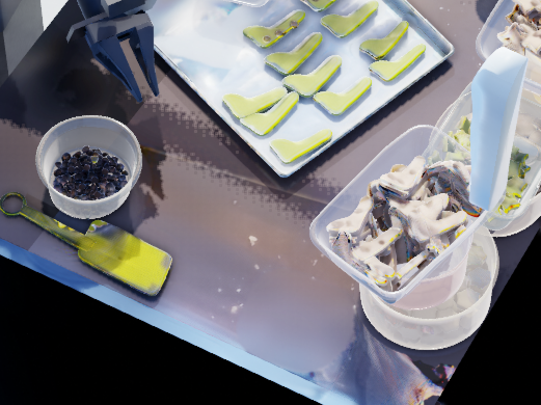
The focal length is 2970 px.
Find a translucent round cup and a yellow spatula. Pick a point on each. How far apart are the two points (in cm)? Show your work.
Translucent round cup: pixel (124, 141), depth: about 330.5 cm
Yellow spatula: pixel (109, 244), depth: about 327.4 cm
Difference across the image: about 11.5 cm
Depth difference = 330.5 - 327.4 = 3.1 cm
Distance = sqrt(difference across the image^2 + depth difference^2) = sqrt(11.5^2 + 3.1^2) = 11.9 cm
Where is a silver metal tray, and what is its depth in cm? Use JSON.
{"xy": [205, 60], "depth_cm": 339.2}
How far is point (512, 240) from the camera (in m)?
3.27
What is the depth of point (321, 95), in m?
3.36
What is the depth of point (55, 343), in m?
3.48
